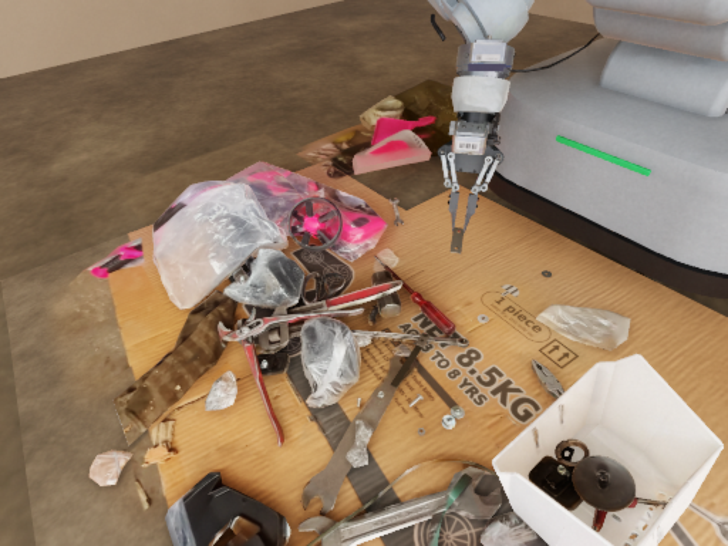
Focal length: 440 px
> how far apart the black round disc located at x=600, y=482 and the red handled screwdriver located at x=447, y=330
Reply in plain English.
Looks like 30 centimetres.
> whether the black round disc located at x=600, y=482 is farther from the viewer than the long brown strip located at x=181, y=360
no
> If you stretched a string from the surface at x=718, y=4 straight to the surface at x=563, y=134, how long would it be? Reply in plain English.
It's about 27 centimetres.
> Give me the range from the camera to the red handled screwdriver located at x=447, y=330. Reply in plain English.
It's 72 centimetres away.
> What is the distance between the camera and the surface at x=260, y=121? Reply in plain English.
Close to 143 centimetres.
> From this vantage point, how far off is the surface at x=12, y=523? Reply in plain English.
It's 56 centimetres away.
